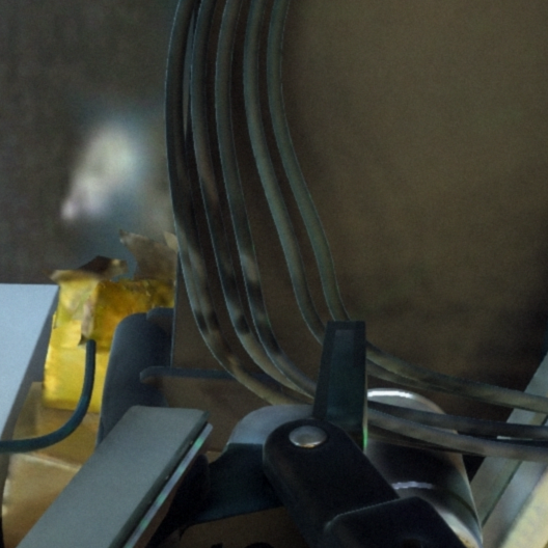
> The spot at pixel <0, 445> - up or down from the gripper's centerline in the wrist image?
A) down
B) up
A
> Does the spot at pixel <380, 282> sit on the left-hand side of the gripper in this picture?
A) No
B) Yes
B
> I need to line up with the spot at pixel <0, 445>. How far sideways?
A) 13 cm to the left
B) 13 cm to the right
A
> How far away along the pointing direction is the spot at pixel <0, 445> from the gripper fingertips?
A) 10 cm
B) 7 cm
B
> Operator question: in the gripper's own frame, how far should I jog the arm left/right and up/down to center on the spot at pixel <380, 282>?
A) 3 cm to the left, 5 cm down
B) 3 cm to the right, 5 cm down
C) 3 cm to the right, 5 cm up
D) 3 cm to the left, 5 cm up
A
